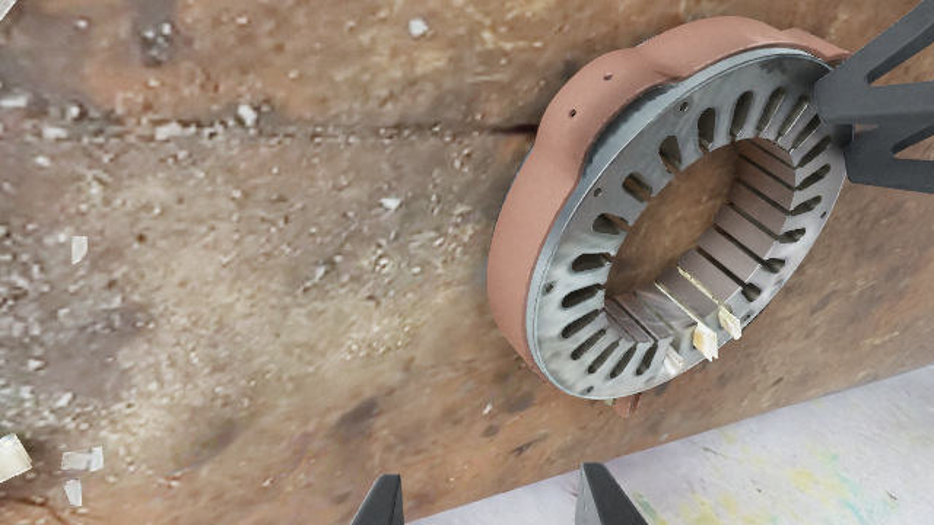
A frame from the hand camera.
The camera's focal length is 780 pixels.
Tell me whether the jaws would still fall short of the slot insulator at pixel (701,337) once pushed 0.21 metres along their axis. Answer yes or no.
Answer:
no
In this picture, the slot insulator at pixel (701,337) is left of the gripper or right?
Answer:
right
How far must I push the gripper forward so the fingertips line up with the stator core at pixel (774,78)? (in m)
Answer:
0.148 metres
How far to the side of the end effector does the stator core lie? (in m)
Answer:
right: 0.090 metres
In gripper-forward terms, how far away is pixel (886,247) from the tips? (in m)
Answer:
0.281 metres
